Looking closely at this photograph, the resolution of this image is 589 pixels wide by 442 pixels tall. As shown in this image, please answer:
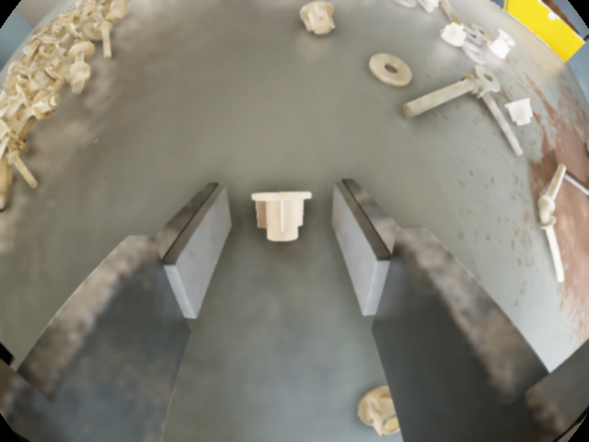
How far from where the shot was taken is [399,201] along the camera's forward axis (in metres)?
0.110

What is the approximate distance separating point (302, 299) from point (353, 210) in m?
0.053

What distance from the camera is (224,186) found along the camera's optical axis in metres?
0.084

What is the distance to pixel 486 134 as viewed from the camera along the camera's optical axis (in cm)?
12.0

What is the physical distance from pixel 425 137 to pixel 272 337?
130 mm

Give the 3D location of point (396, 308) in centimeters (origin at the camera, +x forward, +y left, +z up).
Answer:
(4.1, -1.9, -1.6)

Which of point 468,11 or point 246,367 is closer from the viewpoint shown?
point 246,367

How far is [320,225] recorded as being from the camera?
10.7 cm

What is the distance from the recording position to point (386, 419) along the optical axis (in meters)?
0.072

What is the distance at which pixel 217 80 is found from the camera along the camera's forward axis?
12.3 cm

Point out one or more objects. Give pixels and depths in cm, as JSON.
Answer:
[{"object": "cream plastic fitting", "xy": [321, 20], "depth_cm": 11.9}, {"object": "beige plastic hardware", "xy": [33, 183], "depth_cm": 10.4}]

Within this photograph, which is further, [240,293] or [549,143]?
[549,143]

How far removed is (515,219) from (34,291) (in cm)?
33.1

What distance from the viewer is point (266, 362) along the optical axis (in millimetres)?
95

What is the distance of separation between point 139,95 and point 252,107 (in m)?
0.083

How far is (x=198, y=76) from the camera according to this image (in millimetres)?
124

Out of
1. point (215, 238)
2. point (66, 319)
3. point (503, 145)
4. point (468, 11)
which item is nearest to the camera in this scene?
point (66, 319)

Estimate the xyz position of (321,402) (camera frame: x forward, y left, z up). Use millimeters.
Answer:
(91, -13, -85)
